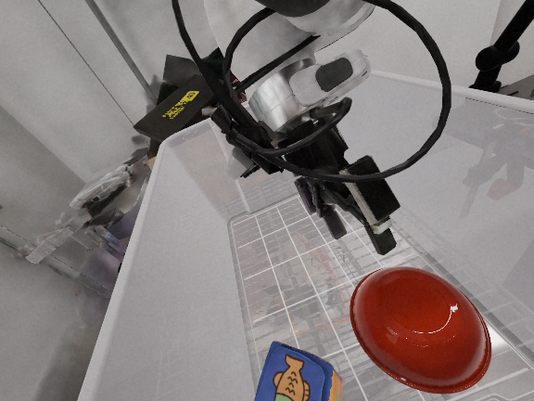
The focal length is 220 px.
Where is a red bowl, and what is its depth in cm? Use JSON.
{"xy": [386, 322], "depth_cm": 27.4}
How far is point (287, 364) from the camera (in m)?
0.247
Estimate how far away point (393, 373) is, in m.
0.274
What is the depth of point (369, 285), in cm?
32.1
